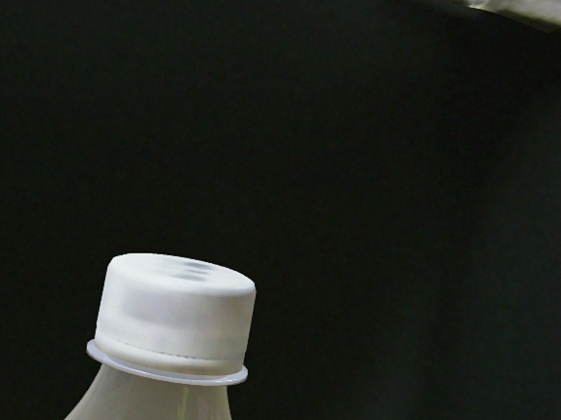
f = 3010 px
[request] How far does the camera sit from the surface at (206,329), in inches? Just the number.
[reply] 23.5
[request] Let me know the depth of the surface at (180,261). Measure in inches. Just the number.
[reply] 24.3
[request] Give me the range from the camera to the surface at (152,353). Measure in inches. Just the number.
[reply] 23.5
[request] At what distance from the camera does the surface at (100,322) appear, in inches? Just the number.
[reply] 23.8
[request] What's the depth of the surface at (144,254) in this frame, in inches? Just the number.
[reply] 24.3
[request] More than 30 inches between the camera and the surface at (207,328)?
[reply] No
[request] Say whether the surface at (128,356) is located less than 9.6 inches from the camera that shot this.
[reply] No
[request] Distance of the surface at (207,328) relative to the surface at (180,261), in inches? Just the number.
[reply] 1.0
